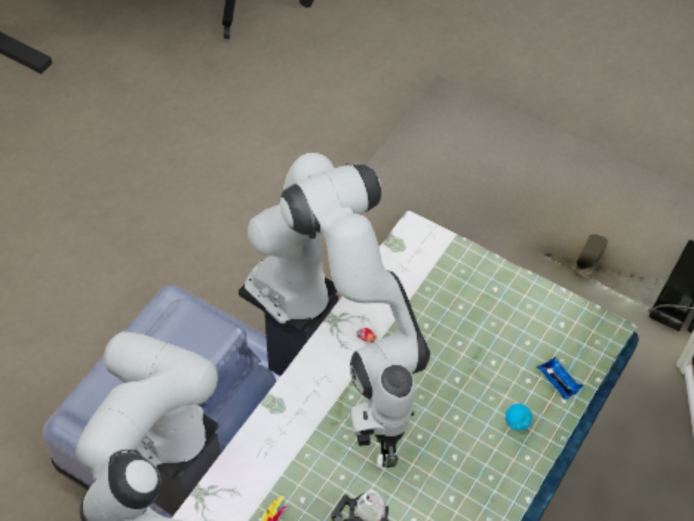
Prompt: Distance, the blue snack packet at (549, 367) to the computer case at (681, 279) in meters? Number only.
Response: 1.22

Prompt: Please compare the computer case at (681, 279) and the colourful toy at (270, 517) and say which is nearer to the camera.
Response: colourful toy

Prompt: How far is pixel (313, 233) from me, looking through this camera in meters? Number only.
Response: 2.38

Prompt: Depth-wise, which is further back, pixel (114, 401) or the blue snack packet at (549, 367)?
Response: blue snack packet at (549, 367)

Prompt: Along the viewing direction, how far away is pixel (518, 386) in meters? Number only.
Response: 2.89

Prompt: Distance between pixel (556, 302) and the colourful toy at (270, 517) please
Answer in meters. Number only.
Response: 0.95

